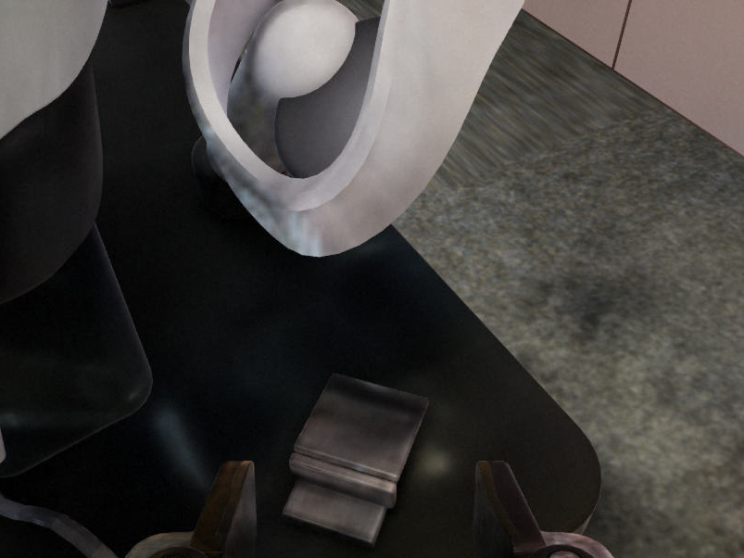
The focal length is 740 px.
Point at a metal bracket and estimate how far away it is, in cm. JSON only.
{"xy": [353, 434], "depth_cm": 21.6}
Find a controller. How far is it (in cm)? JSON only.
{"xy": [359, 132], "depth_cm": 13.7}
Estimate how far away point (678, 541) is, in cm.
101.2
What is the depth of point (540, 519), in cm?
21.3
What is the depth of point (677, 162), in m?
1.543
